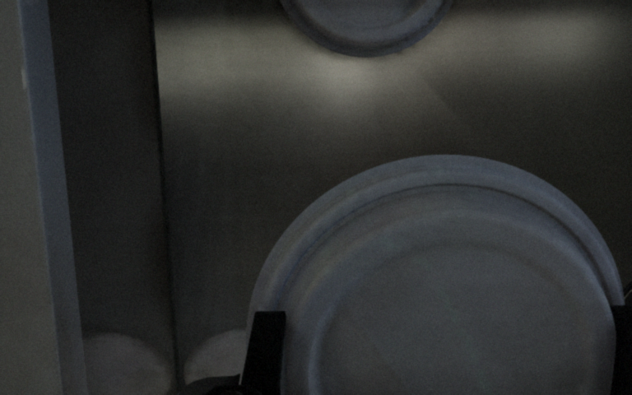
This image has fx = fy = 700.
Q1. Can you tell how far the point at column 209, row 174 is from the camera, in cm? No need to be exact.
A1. Approx. 34 centimeters

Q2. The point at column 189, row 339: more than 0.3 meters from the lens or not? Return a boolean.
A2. True

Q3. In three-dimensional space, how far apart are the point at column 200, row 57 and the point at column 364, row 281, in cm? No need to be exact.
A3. Approx. 21 centimeters

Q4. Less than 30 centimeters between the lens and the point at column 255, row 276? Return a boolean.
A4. False

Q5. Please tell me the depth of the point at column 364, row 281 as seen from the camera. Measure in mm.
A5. Approx. 151 millimeters

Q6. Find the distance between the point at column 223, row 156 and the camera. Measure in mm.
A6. Approx. 341 millimeters

